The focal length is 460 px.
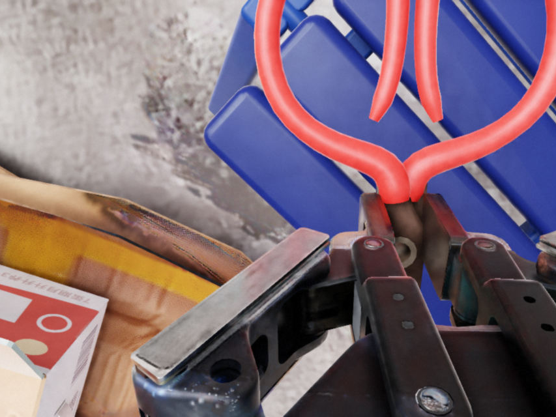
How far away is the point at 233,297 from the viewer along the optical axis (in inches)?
3.87

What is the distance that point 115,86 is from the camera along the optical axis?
505 millimetres

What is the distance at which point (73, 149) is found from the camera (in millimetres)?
528

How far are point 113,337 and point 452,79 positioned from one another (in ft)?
1.262

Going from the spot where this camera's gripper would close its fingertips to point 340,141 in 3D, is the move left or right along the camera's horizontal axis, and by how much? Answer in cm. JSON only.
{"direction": "left", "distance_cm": 2.3}

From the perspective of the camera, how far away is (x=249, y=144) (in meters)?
0.262

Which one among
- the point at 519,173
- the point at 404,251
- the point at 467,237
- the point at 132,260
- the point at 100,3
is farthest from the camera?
the point at 100,3

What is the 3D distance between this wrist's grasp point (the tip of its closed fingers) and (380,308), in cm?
8.2

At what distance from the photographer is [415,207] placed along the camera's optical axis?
0.536ft

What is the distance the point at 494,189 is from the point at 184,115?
0.356 m

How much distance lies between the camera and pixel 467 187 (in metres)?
0.260

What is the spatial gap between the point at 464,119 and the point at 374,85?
5.4cm

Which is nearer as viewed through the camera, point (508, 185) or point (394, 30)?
point (394, 30)

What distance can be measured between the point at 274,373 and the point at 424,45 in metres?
0.111

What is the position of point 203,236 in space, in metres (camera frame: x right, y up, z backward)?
(-0.073, -0.027, -0.452)

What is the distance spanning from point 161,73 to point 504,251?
0.450 meters

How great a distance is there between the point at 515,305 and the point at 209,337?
2.44 inches

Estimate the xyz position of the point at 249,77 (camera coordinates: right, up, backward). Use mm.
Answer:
(-21, 97, -340)

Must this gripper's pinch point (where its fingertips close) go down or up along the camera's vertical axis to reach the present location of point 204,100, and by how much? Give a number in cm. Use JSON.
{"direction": "up", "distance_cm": 12.1}

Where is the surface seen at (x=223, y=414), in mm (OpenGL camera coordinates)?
(-9, -36, -80)

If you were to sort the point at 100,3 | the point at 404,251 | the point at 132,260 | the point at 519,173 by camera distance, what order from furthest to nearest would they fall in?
the point at 100,3 → the point at 132,260 → the point at 519,173 → the point at 404,251

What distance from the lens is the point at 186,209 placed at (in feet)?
1.781

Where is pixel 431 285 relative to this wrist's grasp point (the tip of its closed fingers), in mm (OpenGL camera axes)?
(50, -44, -111)

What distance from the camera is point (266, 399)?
60.9cm

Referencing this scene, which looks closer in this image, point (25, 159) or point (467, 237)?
point (467, 237)

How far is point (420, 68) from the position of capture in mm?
149

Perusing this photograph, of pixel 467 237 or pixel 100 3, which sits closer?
pixel 467 237
